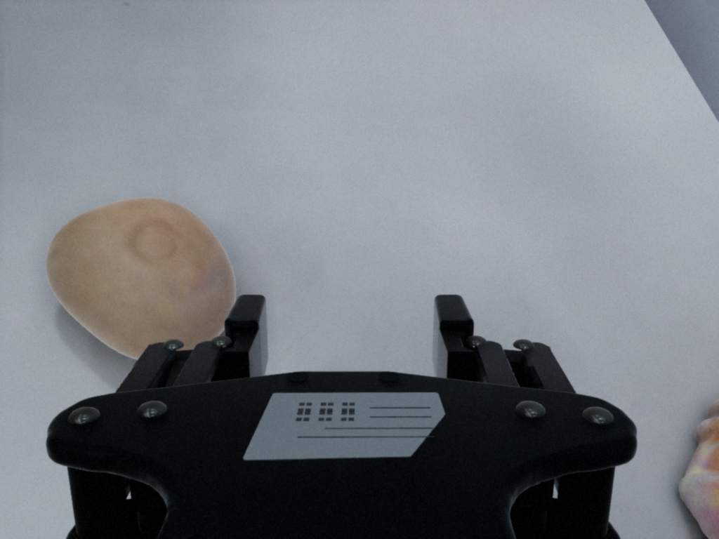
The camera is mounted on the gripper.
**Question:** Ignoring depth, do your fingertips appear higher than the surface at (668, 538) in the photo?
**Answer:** yes

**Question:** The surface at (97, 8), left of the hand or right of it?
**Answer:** left

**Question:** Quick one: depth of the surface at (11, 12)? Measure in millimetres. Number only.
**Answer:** 352

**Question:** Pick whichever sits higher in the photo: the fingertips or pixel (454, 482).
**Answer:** the fingertips

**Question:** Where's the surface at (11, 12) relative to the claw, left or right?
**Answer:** left

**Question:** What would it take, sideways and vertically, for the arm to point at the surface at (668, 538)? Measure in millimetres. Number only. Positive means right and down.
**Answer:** 129, 122

